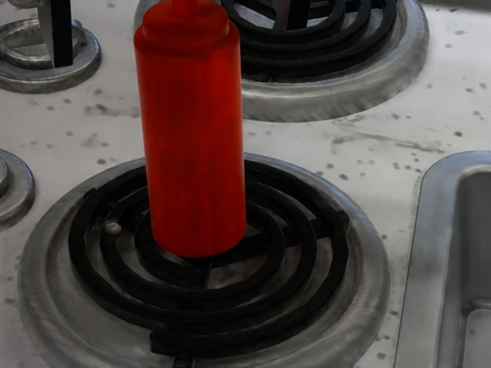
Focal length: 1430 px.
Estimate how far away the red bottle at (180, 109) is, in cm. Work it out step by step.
Physical size ≈ 3.4 cm
Opposite edges: (140, 111), (241, 107)
Apparent size = sqrt((241 - 140)^2 + (111 - 107)^2) = 101 px
Distance = focal length * physical size / apparent size = 1430 * 3.4 / 101 = 48.1 cm
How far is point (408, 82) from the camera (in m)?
0.638
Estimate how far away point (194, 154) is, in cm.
48.2
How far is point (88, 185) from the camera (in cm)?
54.7
